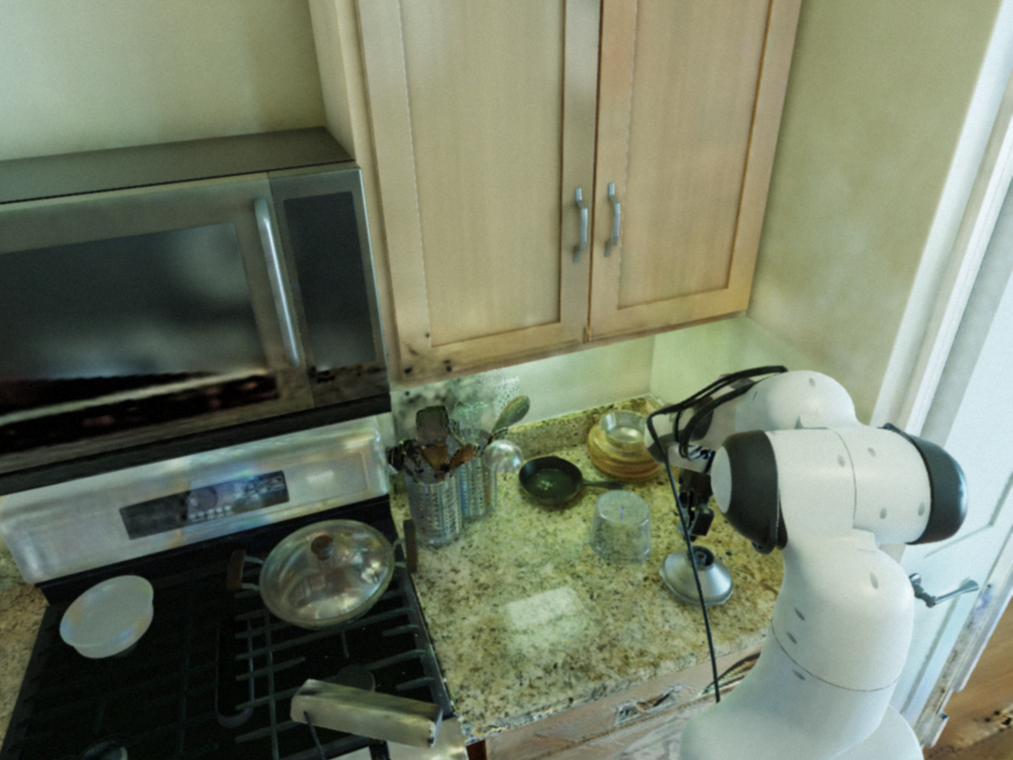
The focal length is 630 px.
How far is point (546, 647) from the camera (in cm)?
119.8
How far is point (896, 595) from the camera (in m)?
0.539
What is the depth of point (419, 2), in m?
0.862
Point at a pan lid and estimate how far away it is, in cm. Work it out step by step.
Location: (318, 594)
Edges: (264, 603), (387, 542)
Size in the image = √((387 − 264)² + (603 − 542)²) = 137 px
Actual size ≈ 26.9 cm
Distance = focal length × actual size / size in the image = 630 × 26.9 / 137 = 123.7 cm
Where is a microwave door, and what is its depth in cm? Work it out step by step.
Location: (189, 263)
Edges: (38, 199), (90, 454)
Size in the image = √((90 − 38)² + (454 − 199)²) = 260 px
Actual size ≈ 37.1 cm
Distance = focal length × actual size / size in the image = 630 × 37.1 / 260 = 89.9 cm
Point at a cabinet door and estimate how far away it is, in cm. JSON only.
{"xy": [683, 142], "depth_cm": 107.3}
